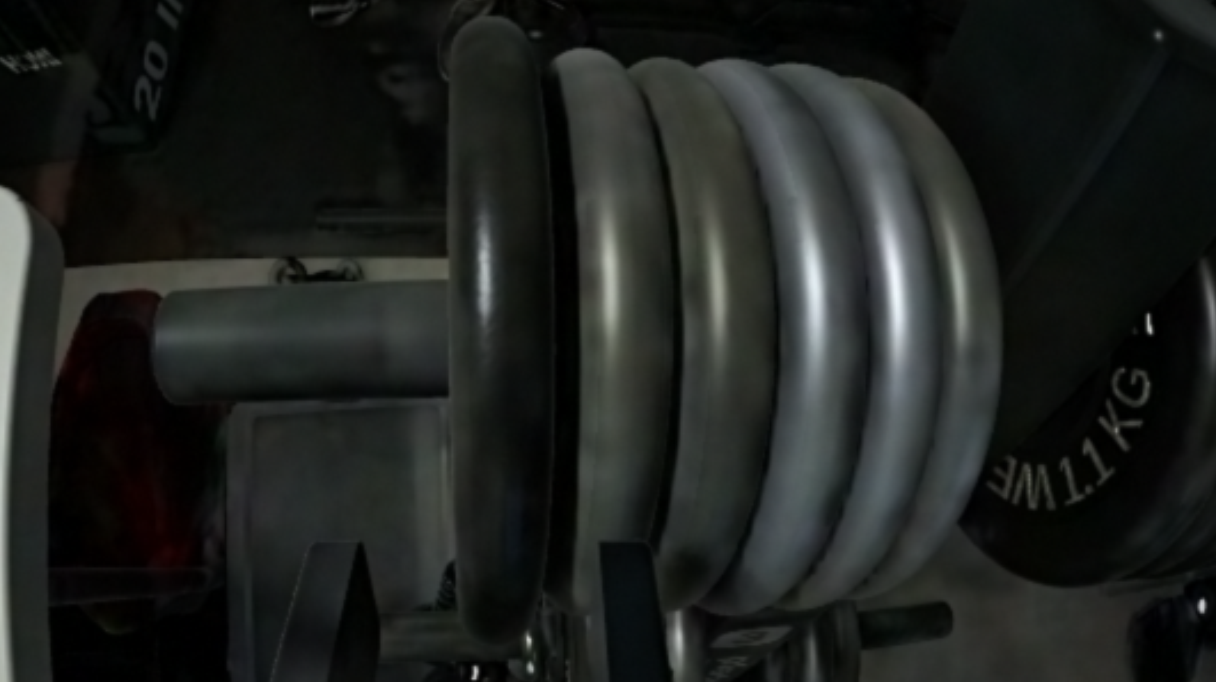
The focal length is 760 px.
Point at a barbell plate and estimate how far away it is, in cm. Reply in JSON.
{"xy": [511, 259], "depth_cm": 9.7}
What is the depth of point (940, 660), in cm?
120.2
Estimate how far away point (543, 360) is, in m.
0.10
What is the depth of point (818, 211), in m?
0.11
